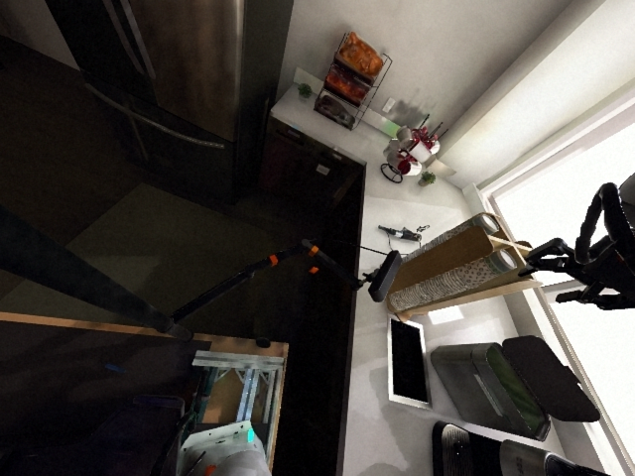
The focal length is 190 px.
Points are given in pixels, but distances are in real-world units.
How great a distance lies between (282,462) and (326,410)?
477 mm

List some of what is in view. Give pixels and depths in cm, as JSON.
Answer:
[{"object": "mug tree", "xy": [418, 148], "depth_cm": 117.7}, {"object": "coffeemaker drip tray", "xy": [454, 455], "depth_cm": 60.2}]

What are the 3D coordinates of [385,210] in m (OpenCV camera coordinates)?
(0.425, -0.171, 1.190)

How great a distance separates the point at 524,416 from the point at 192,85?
6.393ft

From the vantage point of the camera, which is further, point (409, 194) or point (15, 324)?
point (409, 194)

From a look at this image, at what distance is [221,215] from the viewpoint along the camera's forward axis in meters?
1.709

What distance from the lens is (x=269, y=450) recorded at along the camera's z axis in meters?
0.533

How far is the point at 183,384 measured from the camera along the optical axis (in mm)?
557

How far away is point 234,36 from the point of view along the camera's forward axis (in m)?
0.809

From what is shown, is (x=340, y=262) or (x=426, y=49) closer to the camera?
(x=340, y=262)

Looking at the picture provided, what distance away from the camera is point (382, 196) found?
1.256 m

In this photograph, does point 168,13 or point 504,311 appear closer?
point 168,13

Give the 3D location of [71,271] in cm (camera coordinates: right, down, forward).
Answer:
(-19.0, 2.6, 14.7)

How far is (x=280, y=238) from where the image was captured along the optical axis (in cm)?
181.5

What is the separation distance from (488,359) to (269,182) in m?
1.885

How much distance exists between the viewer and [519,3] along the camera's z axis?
113.7 centimetres

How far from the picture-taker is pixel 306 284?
167.9 centimetres

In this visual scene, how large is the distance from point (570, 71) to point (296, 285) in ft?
7.371
